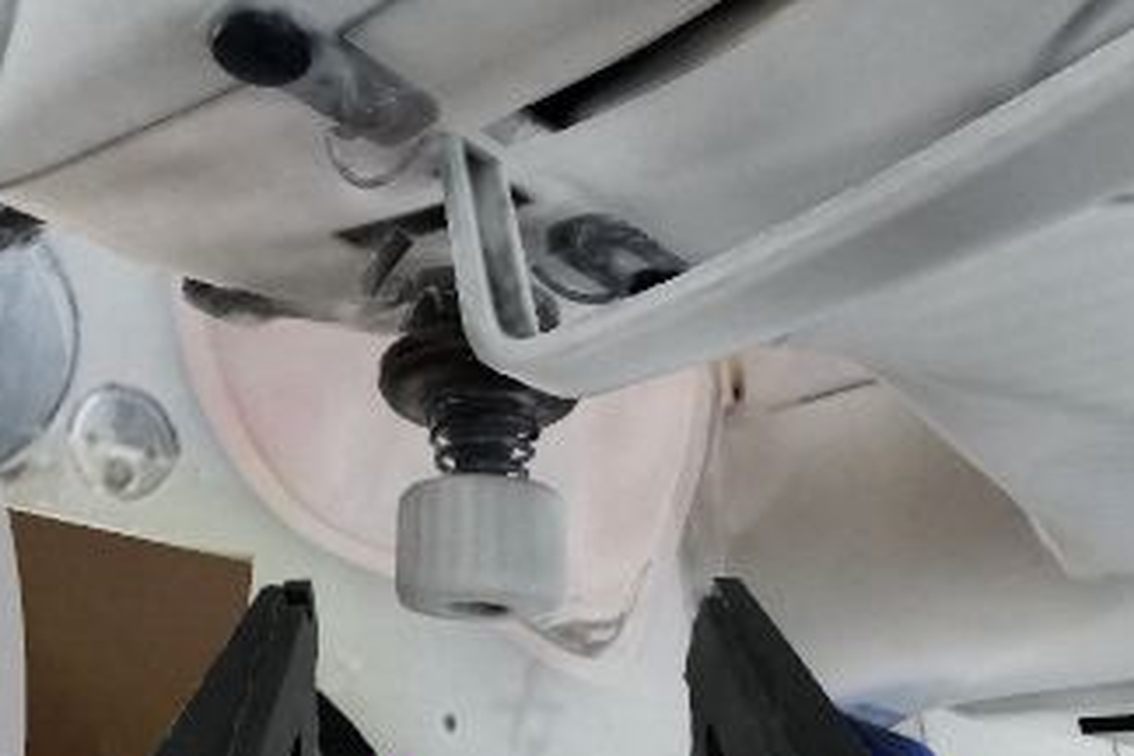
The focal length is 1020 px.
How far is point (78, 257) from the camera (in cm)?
22.8
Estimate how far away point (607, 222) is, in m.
0.100
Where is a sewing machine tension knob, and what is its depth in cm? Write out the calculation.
Location: (449, 537)
Endpoints: (395, 547), (567, 547)
Apparent size = 567 - 395 = 172 px
Physical size ≈ 1.8 cm
Distance = focal length × physical size / apparent size = 1020 × 1.8 / 172 = 10.7 cm
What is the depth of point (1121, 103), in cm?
5.1
